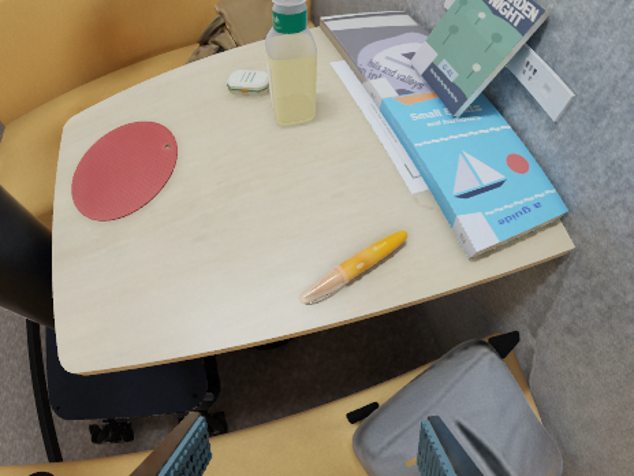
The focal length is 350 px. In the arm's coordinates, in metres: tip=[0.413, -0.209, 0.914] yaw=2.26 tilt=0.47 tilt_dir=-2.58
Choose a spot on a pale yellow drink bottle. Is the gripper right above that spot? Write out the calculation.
Pale yellow drink bottle: pixel (288, 52)
Going straight down, the gripper lands at: (309, 399)
Error right in the image: about -0.036 m
Error up in the image: about 0.364 m
Image right, in the arm's axes = (cos(yaw), sin(yaw)) = (cos(2.26), sin(2.26)) = (-0.636, 0.772)
Image up, in the arm's axes = (-sin(yaw), cos(yaw)) = (-0.772, -0.636)
Move = error right * image right + error up * image up = -0.036 * (-0.636, 0.772) + 0.364 * (-0.772, -0.636) = (-0.258, -0.259) m
New position = tip + move = (0.413, -0.209) + (-0.258, -0.259) = (0.155, -0.468) m
Length of the move = sqrt((-0.258)^2 + (-0.259)^2) = 0.366 m
Lined up (within 0.02 m)? 0.366 >= 0.02, so no
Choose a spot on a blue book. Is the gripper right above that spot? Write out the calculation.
Blue book: pixel (496, 192)
Going straight down, the gripper lands at: (309, 399)
Error right in the image: about 0.236 m
Error up in the image: about 0.250 m
Image right, in the arm's axes = (cos(yaw), sin(yaw)) = (cos(2.26), sin(2.26)) = (-0.636, 0.772)
Image up, in the arm's axes = (-sin(yaw), cos(yaw)) = (-0.772, -0.636)
Move = error right * image right + error up * image up = 0.236 * (-0.636, 0.772) + 0.250 * (-0.772, -0.636) = (-0.343, 0.023) m
New position = tip + move = (0.413, -0.209) + (-0.343, 0.023) = (0.070, -0.186) m
Length of the move = sqrt((-0.343)^2 + 0.023^2) = 0.344 m
Lined up (within 0.02 m)? 0.344 >= 0.02, so no
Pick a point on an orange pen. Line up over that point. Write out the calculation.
Orange pen: pixel (362, 256)
Going straight down, the gripper lands at: (309, 399)
Error right in the image: about 0.053 m
Error up in the image: about 0.159 m
Image right, in the arm's axes = (cos(yaw), sin(yaw)) = (cos(2.26), sin(2.26)) = (-0.636, 0.772)
Image up, in the arm's axes = (-sin(yaw), cos(yaw)) = (-0.772, -0.636)
Move = error right * image right + error up * image up = 0.053 * (-0.636, 0.772) + 0.159 * (-0.772, -0.636) = (-0.156, -0.060) m
New position = tip + move = (0.413, -0.209) + (-0.156, -0.060) = (0.257, -0.269) m
Length of the move = sqrt((-0.156)^2 + (-0.060)^2) = 0.167 m
Lined up before moving (within 0.02 m)? 0.167 >= 0.02, so no
